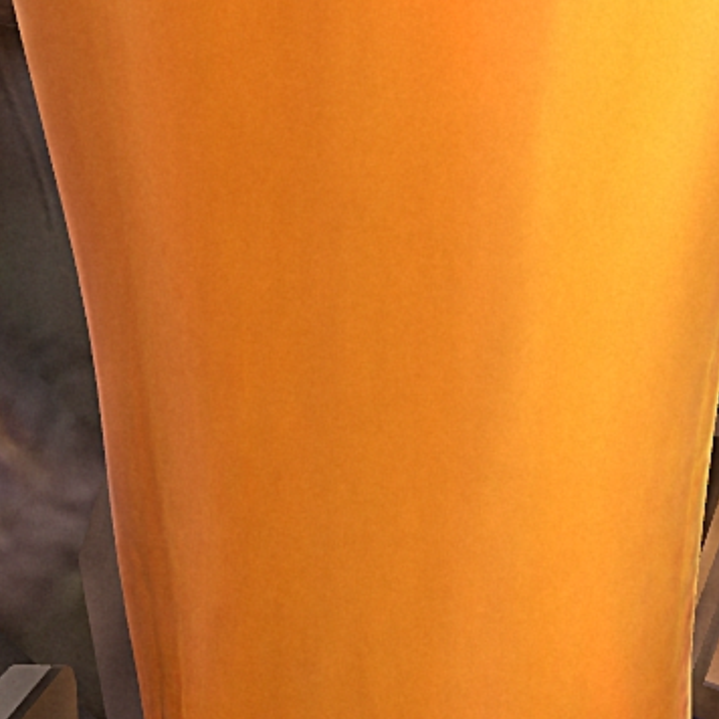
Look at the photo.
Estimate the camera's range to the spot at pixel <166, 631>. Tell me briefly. The z-distance from the camera to the spot at pixel <166, 631> is 5.2 in.
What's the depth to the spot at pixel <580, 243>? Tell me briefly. The distance between the lens and the spot at pixel <580, 243> is 4.2 in.
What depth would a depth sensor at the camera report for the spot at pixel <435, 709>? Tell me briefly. Measured from the camera, the spot at pixel <435, 709> is 4.1 in away.
